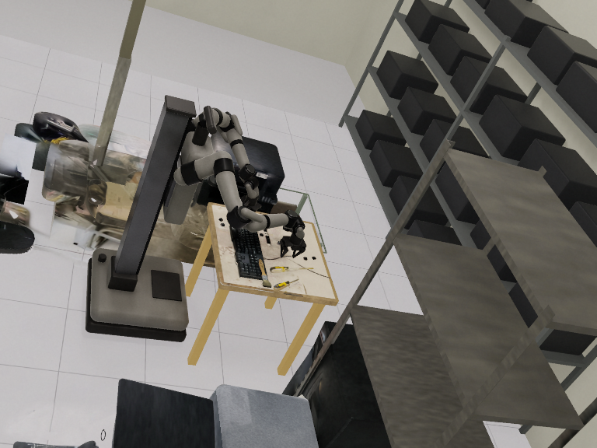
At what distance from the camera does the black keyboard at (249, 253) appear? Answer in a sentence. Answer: The depth at the black keyboard at (249, 253) is 3.31 m.
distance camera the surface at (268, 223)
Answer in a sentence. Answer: The surface at (268, 223) appears at a camera distance of 2.91 m.
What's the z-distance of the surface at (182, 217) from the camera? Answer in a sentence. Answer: Measured from the camera, the surface at (182, 217) is 3.18 m away.
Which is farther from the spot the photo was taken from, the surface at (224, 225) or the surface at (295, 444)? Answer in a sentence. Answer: Between the surface at (224, 225) and the surface at (295, 444), the one lying at greater depth is the surface at (224, 225).
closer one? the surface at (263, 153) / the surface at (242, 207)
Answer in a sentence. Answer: Of the surface at (263, 153) and the surface at (242, 207), the camera is closer to the surface at (242, 207).
